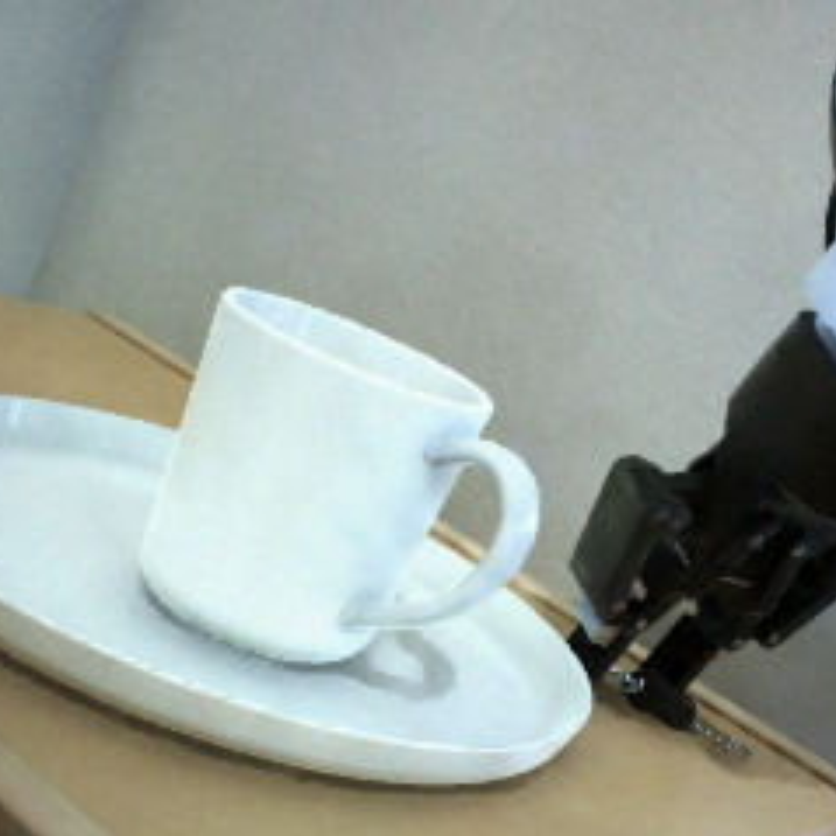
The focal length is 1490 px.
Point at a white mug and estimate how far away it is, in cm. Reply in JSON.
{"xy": [267, 519], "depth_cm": 44.7}
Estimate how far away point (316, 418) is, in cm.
43.9
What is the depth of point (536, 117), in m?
0.866
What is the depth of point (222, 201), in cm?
98.3
